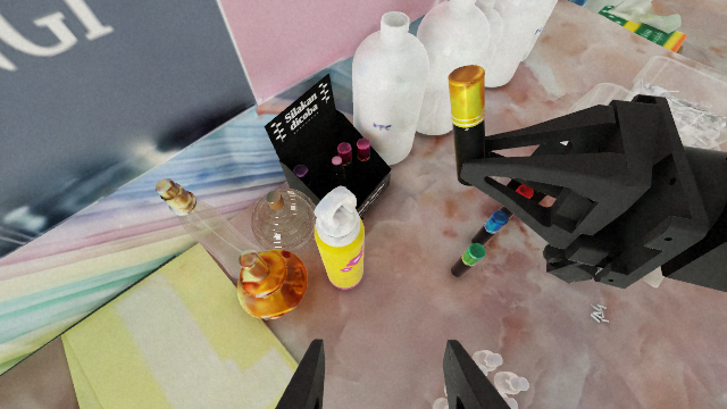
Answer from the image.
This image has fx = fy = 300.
Question: distance camera point column 354, row 50
Answer in meters.
Answer: 0.38

Question: distance camera the yellow paper sheet seen at column 81, row 378
Answer in meters.
Answer: 0.34

Question: distance camera the orange glass perfume bottle seen at column 259, row 292
Answer in meters.
Answer: 0.30

Question: distance camera the yellow spray bottle seen at column 349, row 257
Answer in meters.
Answer: 0.28

Question: distance camera point column 511, row 56
Answer in meters.
Answer: 0.52

Question: distance camera the white bottle seen at column 376, row 118
Answer in meters.
Answer: 0.40

Question: More than 0.27 m between the camera and the gold-capped vial seen at column 468, row 117?
Answer: No

